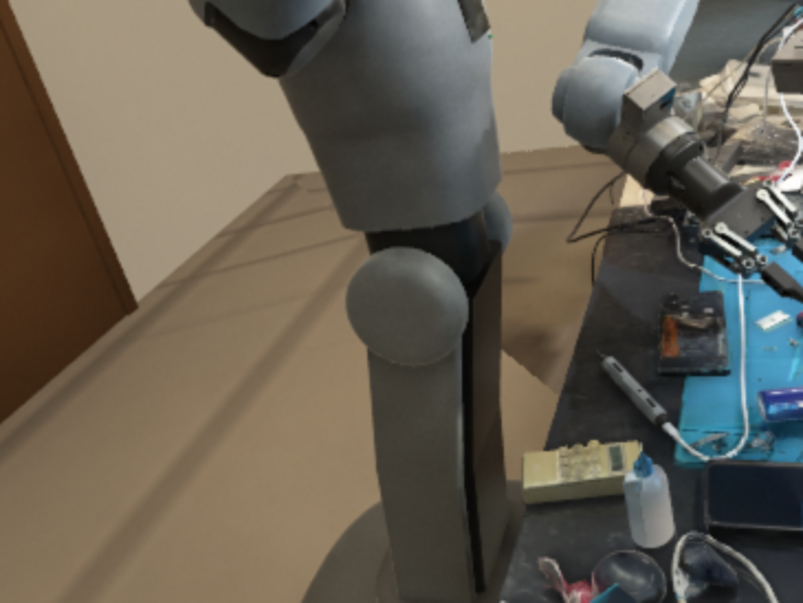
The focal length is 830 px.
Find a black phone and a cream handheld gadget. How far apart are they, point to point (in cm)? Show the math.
Black phone: at (749, 509), depth ≈ 70.2 cm
Cream handheld gadget: at (603, 472), depth ≈ 76.7 cm
Difference across the image ≈ 11.1 cm
Depth difference = 76.7 − 70.2 = 6.5 cm
Distance = √(difference across the image² + depth difference²) = √(11.1² + 6.5²) = 12.9 cm
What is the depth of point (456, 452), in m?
1.046
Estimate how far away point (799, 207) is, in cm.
113.0
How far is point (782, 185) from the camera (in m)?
1.204
